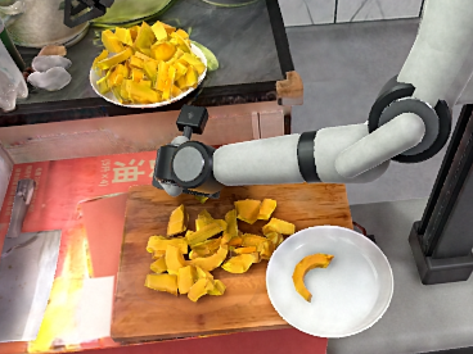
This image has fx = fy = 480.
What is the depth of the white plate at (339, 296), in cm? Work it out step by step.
Real span ≈ 20.1 cm
Opposite edges: (266, 281), (392, 281)
Span in pixels = 392 - 266 = 126 px
Distance = focal length × real span / span in pixels = 480 × 20.1 / 126 = 76.6 cm
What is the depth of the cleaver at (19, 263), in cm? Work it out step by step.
Real span ≈ 10.0 cm
Opposite edges: (0, 259), (55, 271)
Span in pixels = √((55 - 0)² + (271 - 259)²) = 56 px
Distance = focal length × real span / span in pixels = 480 × 10.0 / 56 = 85.7 cm
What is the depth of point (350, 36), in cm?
224.0
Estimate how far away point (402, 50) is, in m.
2.185
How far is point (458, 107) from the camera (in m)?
1.973
